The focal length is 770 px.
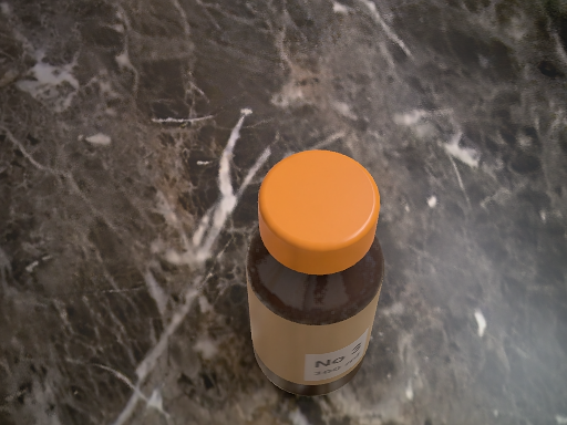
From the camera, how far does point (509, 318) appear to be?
0.30 meters

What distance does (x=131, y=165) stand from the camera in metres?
0.34

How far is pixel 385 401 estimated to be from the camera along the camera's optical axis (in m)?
0.28

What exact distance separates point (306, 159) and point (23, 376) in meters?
0.14

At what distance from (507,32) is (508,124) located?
0.195ft

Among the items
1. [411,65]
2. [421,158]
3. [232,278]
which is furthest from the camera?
[411,65]

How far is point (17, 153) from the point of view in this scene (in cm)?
34.2

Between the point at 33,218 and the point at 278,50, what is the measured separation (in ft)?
0.46

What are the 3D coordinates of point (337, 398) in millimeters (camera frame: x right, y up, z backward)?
(19, -68, -280)

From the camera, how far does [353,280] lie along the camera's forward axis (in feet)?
0.73

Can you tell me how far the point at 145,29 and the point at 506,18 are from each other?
0.592 ft

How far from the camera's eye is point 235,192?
0.33m

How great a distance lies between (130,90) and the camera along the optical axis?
0.36 m

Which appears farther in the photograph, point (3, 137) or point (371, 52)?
point (371, 52)

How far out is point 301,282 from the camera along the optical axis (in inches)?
8.62

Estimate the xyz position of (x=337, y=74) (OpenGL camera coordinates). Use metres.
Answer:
(0.025, 0.065, -0.367)

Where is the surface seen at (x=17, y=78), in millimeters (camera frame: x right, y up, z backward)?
(-126, 64, -366)

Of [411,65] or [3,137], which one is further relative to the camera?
[411,65]

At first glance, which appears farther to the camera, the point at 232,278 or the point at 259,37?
the point at 259,37

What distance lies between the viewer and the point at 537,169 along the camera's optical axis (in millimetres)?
336

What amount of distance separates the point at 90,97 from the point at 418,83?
0.15m

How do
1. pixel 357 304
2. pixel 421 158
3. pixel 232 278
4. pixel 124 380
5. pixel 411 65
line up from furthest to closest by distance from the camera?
pixel 411 65
pixel 421 158
pixel 232 278
pixel 124 380
pixel 357 304

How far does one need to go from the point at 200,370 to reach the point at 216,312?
2.4 cm
